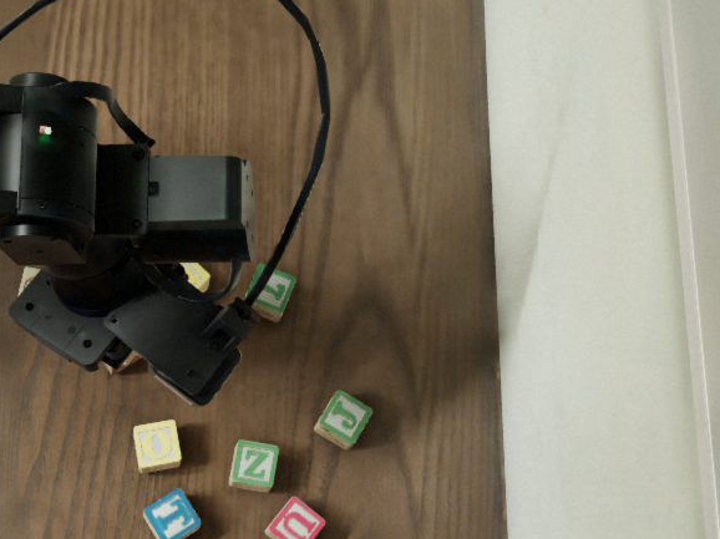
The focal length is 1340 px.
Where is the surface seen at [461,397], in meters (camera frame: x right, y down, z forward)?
(0.077, 0.097, 1.013)

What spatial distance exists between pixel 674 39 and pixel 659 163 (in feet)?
0.217

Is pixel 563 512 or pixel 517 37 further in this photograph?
pixel 517 37

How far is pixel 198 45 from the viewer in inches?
41.70

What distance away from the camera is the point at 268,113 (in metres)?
1.052

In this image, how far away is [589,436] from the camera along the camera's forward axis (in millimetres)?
810

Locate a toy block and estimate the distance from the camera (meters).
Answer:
[345, 411], 0.965 meters

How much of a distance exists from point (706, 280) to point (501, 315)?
0.380 m

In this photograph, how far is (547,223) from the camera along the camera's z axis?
0.910m

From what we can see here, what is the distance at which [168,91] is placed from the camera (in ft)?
3.427

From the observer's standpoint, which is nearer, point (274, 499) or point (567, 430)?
point (567, 430)

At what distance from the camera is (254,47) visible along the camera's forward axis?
1.066 metres

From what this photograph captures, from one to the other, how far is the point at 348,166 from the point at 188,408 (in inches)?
8.96

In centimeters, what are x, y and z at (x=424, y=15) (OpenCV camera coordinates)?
(5.3, -20.9, 109.7)

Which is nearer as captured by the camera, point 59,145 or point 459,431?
point 59,145

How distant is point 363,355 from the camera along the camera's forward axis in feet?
3.313

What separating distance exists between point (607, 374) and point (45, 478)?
0.412 m

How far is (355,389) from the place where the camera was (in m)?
1.002
